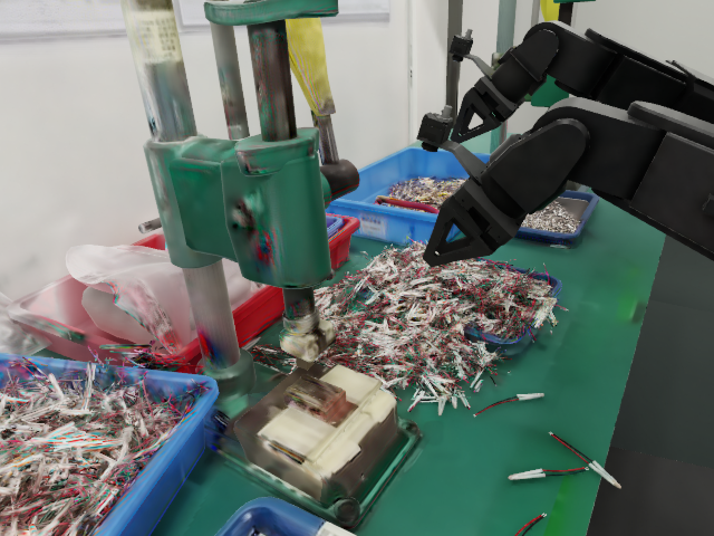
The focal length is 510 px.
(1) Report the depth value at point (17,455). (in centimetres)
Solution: 36.1 cm
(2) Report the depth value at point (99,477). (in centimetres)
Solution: 34.5 cm
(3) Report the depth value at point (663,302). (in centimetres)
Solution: 201.9 cm
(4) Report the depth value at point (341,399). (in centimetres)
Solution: 40.2 cm
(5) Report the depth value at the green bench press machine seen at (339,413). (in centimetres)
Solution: 39.8 cm
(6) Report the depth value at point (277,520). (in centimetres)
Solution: 34.7 cm
